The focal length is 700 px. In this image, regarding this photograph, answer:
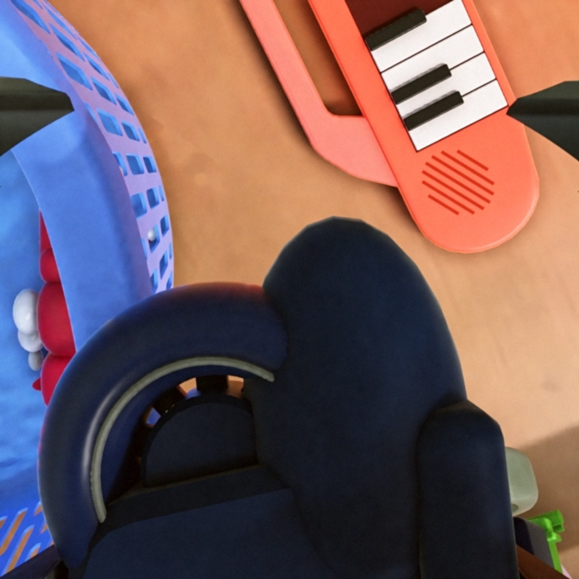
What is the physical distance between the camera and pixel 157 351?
104mm

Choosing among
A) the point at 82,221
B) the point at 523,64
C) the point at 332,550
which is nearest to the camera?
the point at 332,550

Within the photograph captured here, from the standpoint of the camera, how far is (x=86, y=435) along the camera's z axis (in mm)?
105

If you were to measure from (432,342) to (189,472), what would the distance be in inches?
1.68

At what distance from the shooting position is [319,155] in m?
0.411

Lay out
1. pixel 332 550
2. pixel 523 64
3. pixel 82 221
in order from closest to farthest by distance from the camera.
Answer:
pixel 332 550
pixel 82 221
pixel 523 64

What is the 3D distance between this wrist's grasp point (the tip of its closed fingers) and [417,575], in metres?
0.040

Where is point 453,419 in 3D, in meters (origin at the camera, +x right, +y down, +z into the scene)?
(0.023, 0.019, 0.100)

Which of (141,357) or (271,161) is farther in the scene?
(271,161)

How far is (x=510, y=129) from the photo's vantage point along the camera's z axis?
0.375 m

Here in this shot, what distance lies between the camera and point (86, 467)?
10.6 cm

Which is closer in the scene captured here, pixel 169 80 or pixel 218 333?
pixel 218 333

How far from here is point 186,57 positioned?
1.327 ft

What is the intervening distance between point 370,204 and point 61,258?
10.92 inches

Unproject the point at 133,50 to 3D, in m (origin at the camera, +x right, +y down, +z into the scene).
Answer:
(-0.091, -0.139, 0.406)

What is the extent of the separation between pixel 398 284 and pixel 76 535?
61mm

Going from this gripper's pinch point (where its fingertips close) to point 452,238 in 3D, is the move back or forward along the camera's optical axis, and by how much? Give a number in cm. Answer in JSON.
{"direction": "forward", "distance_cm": 25.3}

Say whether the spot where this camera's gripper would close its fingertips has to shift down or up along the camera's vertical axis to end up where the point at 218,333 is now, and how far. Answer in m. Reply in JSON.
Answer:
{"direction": "up", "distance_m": 0.041}

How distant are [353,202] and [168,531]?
1.077 ft

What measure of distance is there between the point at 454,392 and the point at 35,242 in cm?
37.5

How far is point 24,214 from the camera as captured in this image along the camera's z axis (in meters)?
0.427

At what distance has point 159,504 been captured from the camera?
105mm

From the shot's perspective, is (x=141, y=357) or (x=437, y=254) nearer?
(x=141, y=357)

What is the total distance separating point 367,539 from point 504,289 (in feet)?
1.121

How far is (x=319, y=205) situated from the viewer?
41.7 cm

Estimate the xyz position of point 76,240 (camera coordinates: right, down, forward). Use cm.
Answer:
(-4.8, -1.1, 15.9)

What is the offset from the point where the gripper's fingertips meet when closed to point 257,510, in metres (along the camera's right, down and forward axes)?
(-0.004, -0.015, -0.034)
